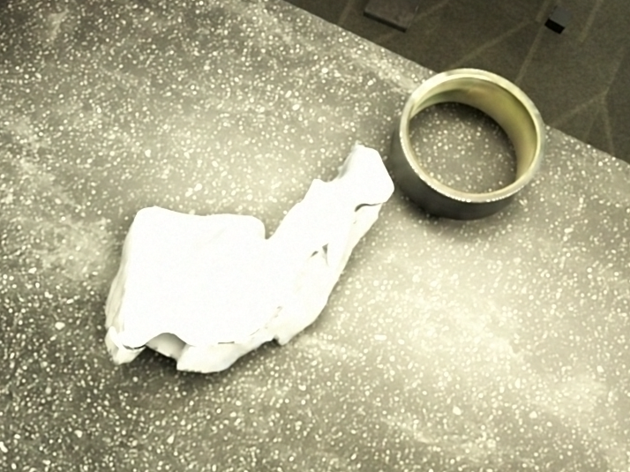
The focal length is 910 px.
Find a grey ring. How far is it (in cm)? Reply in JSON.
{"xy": [504, 108], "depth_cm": 57.1}
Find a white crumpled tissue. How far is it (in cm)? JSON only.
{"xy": [183, 315], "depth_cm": 51.8}
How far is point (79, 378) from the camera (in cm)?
55.9
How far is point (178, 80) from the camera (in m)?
0.598
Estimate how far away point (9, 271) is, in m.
0.571
